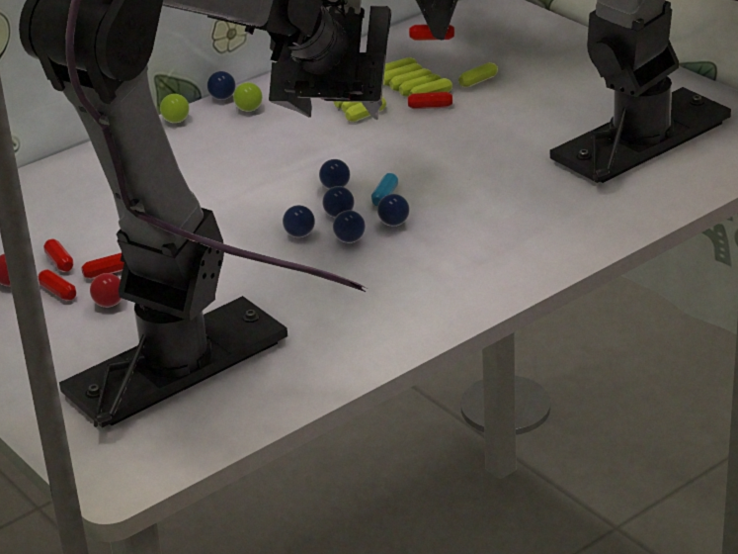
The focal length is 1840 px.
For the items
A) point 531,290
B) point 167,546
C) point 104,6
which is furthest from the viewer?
point 167,546

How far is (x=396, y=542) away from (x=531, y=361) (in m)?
0.474

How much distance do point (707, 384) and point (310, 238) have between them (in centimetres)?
115.5

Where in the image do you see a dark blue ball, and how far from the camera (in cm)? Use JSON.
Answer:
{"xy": [349, 225], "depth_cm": 188.2}

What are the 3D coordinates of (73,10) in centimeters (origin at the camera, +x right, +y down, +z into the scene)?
(-23.2, -21.0, 144.9)

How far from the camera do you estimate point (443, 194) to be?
1976 mm

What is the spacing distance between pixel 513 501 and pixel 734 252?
0.596 m

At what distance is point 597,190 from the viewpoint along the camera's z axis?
1965mm

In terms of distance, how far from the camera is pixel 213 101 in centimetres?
218.2

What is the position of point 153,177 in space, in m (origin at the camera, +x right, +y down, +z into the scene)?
(-0.186, -0.086, 1.588)

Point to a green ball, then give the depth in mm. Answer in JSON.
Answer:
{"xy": [242, 94], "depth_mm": 2133}

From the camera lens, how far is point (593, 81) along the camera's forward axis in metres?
2.171

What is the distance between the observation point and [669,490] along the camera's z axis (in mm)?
2681

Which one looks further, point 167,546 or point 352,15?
point 167,546

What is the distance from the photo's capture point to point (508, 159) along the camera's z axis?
202.9cm

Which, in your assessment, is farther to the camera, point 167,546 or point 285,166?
point 167,546

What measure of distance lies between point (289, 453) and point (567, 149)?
952 mm

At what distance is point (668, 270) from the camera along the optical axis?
93.54 inches

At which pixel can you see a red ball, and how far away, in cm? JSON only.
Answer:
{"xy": [104, 297], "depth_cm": 180.9}

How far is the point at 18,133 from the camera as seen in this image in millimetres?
2062
